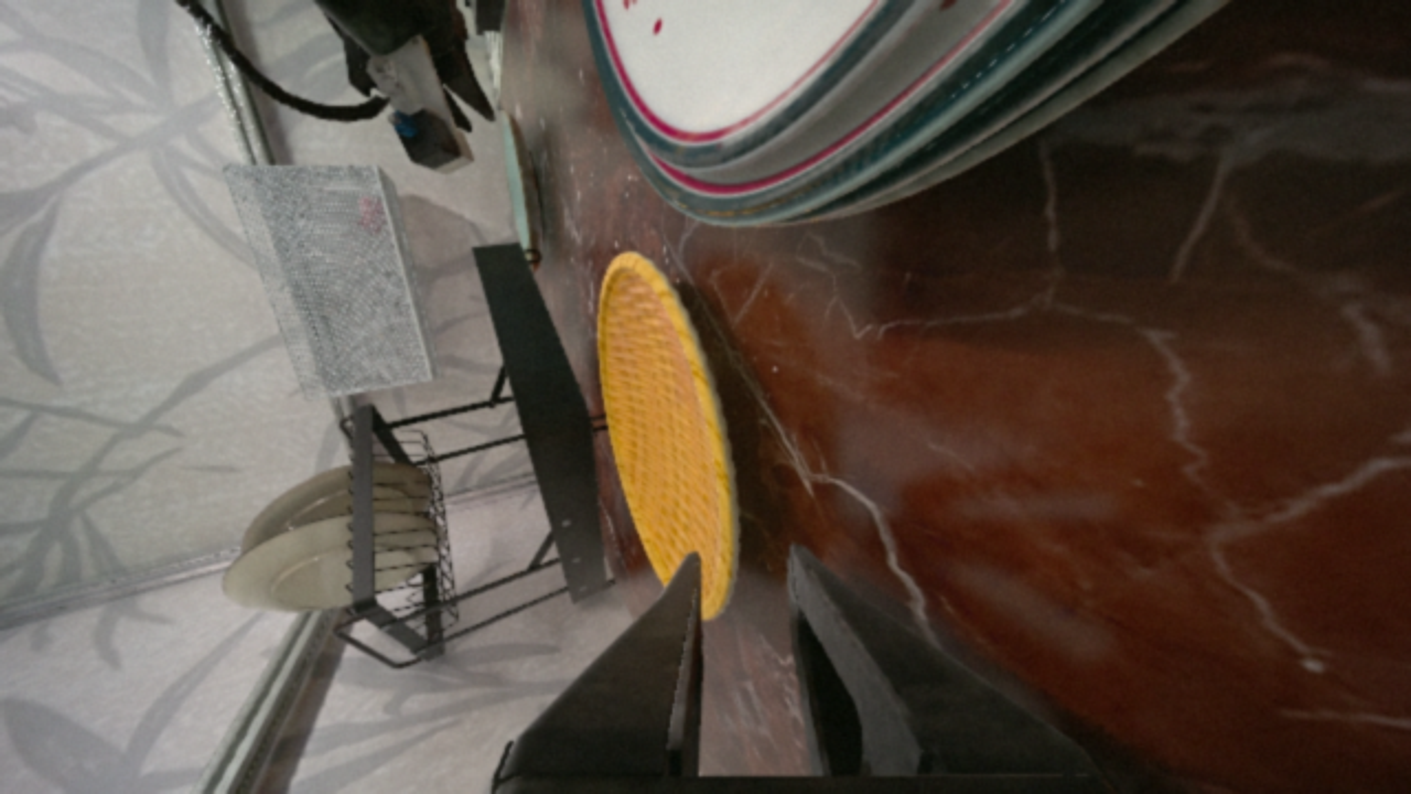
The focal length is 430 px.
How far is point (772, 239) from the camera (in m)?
0.134
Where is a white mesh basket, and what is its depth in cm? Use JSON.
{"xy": [389, 186], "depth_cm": 72.6}
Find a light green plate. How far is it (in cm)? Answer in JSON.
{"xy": [525, 164], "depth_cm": 49.1}
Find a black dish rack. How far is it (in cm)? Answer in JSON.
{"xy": [532, 380], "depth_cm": 35.0}
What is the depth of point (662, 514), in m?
0.256
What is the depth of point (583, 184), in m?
0.335
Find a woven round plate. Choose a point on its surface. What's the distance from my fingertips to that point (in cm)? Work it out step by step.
Where the fingertips would meet: pixel (742, 575), depth ≈ 12.7 cm
Woven round plate: pixel (655, 473), depth ≈ 26.3 cm
Forward = object depth − fingertip depth = 26.3 − 12.7 = 13.6 cm
Right of the fingertips ≈ -4.1 cm
Down from the fingertips ≈ -0.6 cm
Total distance = √(forward² + right² + down²) = √(13.6² + (-4.1)² + (-0.6)²) = 14.2 cm
